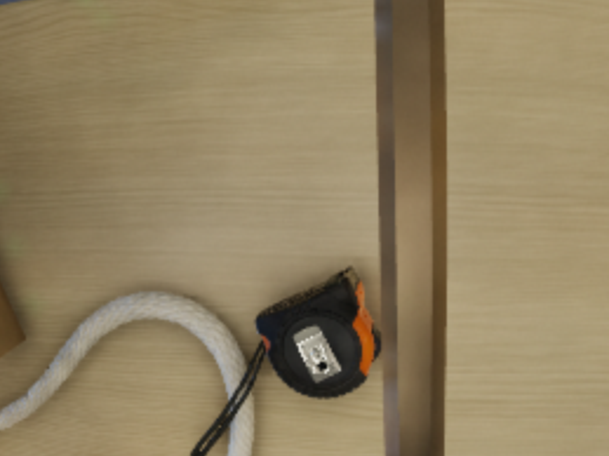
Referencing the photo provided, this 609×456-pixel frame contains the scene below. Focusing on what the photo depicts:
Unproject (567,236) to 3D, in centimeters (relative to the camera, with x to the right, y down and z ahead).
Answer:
(16.6, 0.4, 37.1)

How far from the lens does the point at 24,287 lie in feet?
1.49

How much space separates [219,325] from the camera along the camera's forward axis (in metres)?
0.42

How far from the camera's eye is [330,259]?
40.4cm

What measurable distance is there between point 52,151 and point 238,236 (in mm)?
152

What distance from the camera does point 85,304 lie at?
1.464ft

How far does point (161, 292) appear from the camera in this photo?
424mm

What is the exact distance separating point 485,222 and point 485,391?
0.390ft

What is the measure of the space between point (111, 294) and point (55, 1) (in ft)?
0.70

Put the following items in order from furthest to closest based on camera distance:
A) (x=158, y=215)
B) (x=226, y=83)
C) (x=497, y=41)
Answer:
(x=158, y=215) → (x=226, y=83) → (x=497, y=41)

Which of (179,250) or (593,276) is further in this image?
(179,250)

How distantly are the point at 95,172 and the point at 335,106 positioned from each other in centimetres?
17.4

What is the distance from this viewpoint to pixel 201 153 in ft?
1.33

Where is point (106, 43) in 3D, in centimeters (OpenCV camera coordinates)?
(-13.7, -12.5, 40.2)

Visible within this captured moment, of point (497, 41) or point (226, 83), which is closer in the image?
point (497, 41)

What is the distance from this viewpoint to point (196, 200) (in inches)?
16.24

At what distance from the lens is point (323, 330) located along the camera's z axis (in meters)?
0.38
